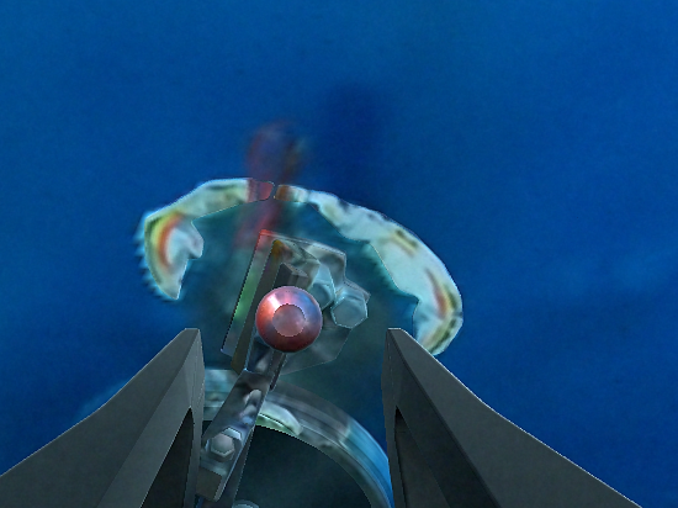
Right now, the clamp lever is 1.0 centimeters from the gripper tips.
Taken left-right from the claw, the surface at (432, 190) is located 4.4 centimeters right.
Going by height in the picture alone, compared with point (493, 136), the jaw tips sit lower.
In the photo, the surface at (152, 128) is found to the left of the gripper.
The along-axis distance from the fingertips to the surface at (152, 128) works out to 9.8 centimeters.
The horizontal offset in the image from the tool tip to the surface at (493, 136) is 6.0 centimeters right.
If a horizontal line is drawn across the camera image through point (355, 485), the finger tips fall above it.
